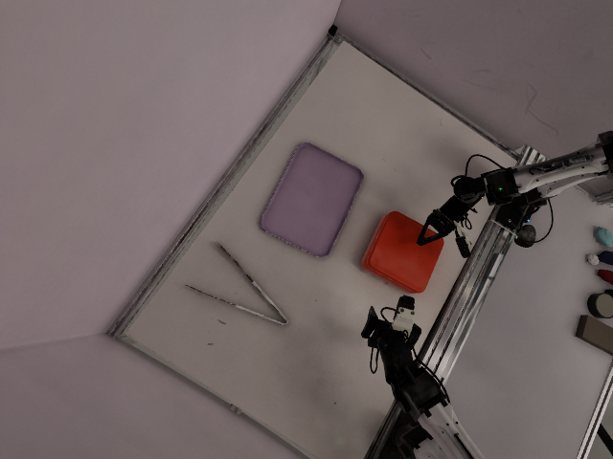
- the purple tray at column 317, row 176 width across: 0.226 m
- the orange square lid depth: 1.130 m
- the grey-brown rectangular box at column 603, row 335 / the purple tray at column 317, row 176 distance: 1.005 m
